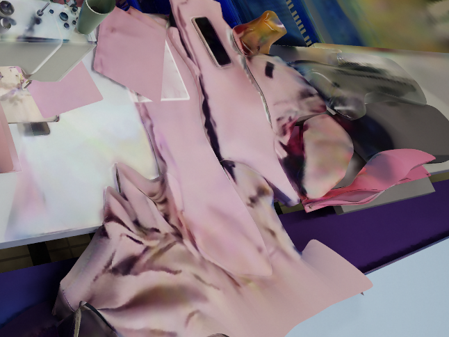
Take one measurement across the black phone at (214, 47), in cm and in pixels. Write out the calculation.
Real size ≈ 15.3 cm
Opposite edges: (197, 16), (225, 66)
Apparent size = √((225 − 197)² + (66 − 16)²) = 57 px
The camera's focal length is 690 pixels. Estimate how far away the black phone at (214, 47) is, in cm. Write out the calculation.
Distance from the camera = focal length × real size ÷ apparent size = 690 × 15.3 ÷ 57 = 185.2 cm
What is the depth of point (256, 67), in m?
1.858
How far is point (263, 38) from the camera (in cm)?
187.0
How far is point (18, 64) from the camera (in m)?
1.208
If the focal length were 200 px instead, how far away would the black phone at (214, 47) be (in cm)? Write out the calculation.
Distance from the camera = focal length × real size ÷ apparent size = 200 × 15.3 ÷ 57 = 53.7 cm
